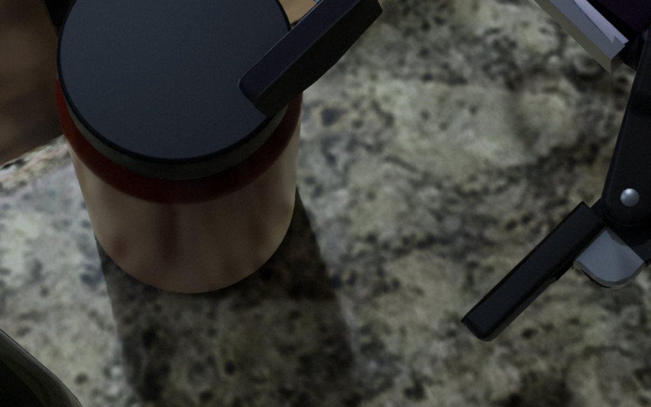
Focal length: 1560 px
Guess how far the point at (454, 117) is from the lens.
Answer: 560 mm or so.
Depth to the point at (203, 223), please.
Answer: 461 mm, roughly.
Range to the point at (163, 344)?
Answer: Around 528 mm.
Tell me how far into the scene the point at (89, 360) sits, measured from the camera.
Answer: That's 525 mm.
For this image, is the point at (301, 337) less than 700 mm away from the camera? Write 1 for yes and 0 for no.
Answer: 1
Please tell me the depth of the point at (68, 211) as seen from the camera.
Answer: Roughly 542 mm from the viewpoint.
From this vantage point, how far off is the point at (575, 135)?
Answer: The camera is 560 mm from the point at (575, 135).
